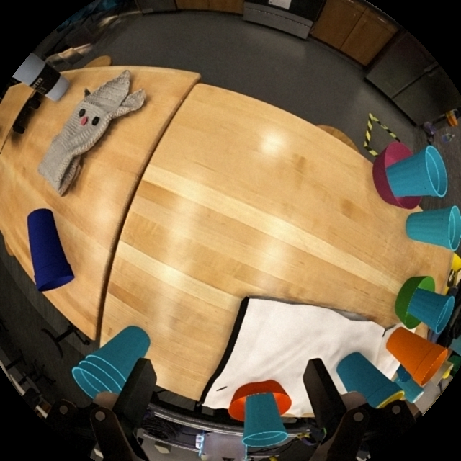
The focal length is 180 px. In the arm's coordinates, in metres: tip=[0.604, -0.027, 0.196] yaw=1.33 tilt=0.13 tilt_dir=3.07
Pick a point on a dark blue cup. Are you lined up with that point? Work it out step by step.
Dark blue cup: pixel (39, 221)
Going straight down, the gripper lands at: (232, 277)
Gap right in the image ≈ -0.363 m
Gap up in the image ≈ 0.088 m
Image right, in the arm's axes = (cos(yaw), sin(yaw)) = (cos(1.33), sin(1.33)) = (0.238, 0.971)
Image up, in the arm's axes = (-sin(yaw), cos(yaw)) = (-0.971, 0.238)
Move = gap right · image right + gap up · image up = -0.363 · (0.238, 0.971) + 0.088 · (-0.971, 0.238) = (-0.172, -0.332) m
Target = tip + move = (0.604, -0.027) + (-0.172, -0.332) = (0.432, -0.359) m
Distance to move = √((-0.172)² + (-0.332)²) = 0.374 m
Lined up (within 0.02 m)? 0.374 ≥ 0.02, so no
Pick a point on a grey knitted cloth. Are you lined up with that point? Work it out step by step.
Grey knitted cloth: pixel (64, 170)
Going straight down, the gripper lands at: (232, 277)
Gap right in the image ≈ -0.312 m
Gap up in the image ≈ 0.182 m
Image right, in the arm's axes = (cos(yaw), sin(yaw)) = (cos(1.33), sin(1.33)) = (0.238, 0.971)
Image up, in the arm's axes = (-sin(yaw), cos(yaw)) = (-0.971, 0.238)
Move = gap right · image right + gap up · image up = -0.312 · (0.238, 0.971) + 0.182 · (-0.971, 0.238) = (-0.251, -0.260) m
Target = tip + move = (0.604, -0.027) + (-0.251, -0.260) = (0.353, -0.287) m
Distance to move = √((-0.251)² + (-0.260)²) = 0.361 m
Lined up (within 0.02 m)? 0.361 ≥ 0.02, so no
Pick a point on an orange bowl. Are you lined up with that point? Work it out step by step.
Orange bowl: pixel (234, 406)
Going straight down, the gripper lands at: (232, 277)
Gap right in the image ≈ 0.005 m
Gap up in the image ≈ -0.282 m
Image right, in the arm's axes = (cos(yaw), sin(yaw)) = (cos(1.33), sin(1.33)) = (0.238, 0.971)
Image up, in the arm's axes = (-sin(yaw), cos(yaw)) = (-0.971, 0.238)
Move = gap right · image right + gap up · image up = 0.005 · (0.238, 0.971) + (-0.282) · (-0.971, 0.238) = (0.275, -0.062) m
Target = tip + move = (0.604, -0.027) + (0.275, -0.062) = (0.879, -0.089) m
Distance to move = √(0.275² + (-0.062)²) = 0.282 m
Lined up (within 0.02 m)? 0.282 ≥ 0.02, so no
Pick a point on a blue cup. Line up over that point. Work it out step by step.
Blue cup: pixel (424, 171)
Going straight down, the gripper lands at: (232, 277)
Gap right in the image ≈ 0.257 m
Gap up in the image ≈ 0.153 m
Image right, in the arm's axes = (cos(yaw), sin(yaw)) = (cos(1.33), sin(1.33)) = (0.238, 0.971)
Image up, in the arm's axes = (-sin(yaw), cos(yaw)) = (-0.971, 0.238)
Move = gap right · image right + gap up · image up = 0.257 · (0.238, 0.971) + 0.153 · (-0.971, 0.238) = (-0.087, 0.286) m
Target = tip + move = (0.604, -0.027) + (-0.087, 0.286) = (0.517, 0.259) m
Distance to move = √((-0.087)² + 0.286²) = 0.299 m
Lined up before the move (within 0.02 m)? 0.299 ≥ 0.02, so no
